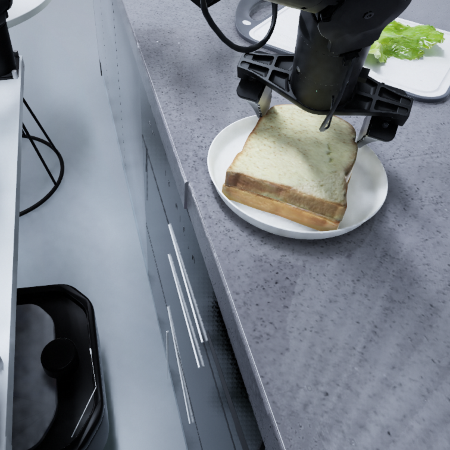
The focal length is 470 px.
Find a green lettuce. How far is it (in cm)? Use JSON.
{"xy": [390, 38], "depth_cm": 69.9}
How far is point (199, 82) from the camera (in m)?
0.627
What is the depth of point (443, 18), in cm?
82.2
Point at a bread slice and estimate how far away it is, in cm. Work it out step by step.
Position in the image: (296, 143)
Opposite edges: (246, 139), (351, 173)
Size in the image = √((351 - 246)² + (173 - 139)²) = 110 px
Actual size ≈ 10.6 cm
Depth = focal length × actual size / size in the image = 470 × 10.6 / 110 = 45.3 cm
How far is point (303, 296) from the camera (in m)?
0.383
